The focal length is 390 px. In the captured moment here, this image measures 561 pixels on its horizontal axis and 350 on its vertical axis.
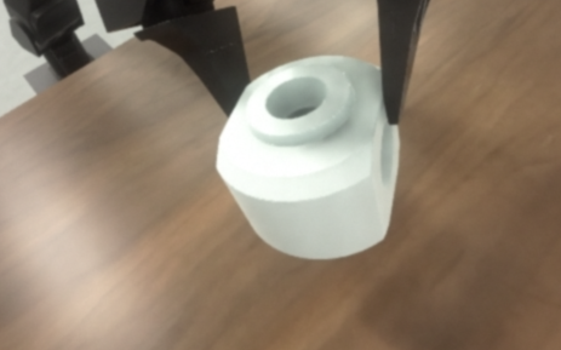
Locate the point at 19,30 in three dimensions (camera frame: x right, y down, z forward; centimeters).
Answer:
(-33.6, -18.6, 46.6)

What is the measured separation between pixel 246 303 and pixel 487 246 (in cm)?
17.6

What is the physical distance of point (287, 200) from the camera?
158mm

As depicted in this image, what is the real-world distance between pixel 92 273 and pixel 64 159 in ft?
0.430

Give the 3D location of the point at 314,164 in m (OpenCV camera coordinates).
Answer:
(0.013, -0.004, 0.156)

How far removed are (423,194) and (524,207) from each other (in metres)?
0.069

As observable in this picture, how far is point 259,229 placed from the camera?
0.638 feet

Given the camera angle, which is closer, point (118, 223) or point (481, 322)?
point (481, 322)

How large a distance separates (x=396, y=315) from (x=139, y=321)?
179 millimetres

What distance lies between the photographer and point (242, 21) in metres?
0.464

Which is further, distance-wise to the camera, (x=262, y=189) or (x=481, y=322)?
(x=481, y=322)

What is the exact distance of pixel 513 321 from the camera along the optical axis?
268 millimetres

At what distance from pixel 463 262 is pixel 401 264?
41mm

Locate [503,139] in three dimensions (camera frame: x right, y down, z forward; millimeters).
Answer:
(184, -30, 344)

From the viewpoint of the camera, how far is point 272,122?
6.66 inches

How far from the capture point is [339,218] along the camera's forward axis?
0.167 metres

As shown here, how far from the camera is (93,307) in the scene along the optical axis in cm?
28.7

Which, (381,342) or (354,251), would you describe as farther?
(381,342)

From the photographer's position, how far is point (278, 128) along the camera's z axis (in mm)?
165

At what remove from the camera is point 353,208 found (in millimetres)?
164

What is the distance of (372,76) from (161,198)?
0.223 m

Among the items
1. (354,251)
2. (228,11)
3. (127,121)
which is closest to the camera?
(354,251)

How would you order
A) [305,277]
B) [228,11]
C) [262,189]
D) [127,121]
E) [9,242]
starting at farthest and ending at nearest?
[127,121]
[9,242]
[305,277]
[228,11]
[262,189]
